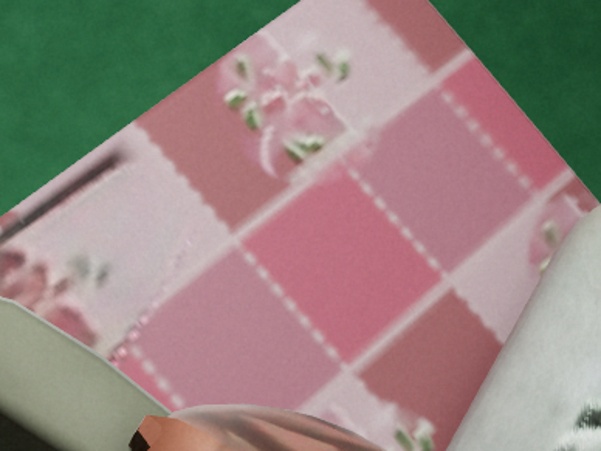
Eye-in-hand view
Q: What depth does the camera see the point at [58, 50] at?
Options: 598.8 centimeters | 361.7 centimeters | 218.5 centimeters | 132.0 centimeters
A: 132.0 centimeters
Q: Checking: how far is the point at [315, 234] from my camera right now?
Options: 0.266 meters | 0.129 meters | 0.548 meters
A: 0.548 meters
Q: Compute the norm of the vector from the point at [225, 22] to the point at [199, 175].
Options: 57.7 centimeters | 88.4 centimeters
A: 88.4 centimeters
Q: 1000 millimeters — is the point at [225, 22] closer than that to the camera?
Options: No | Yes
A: No
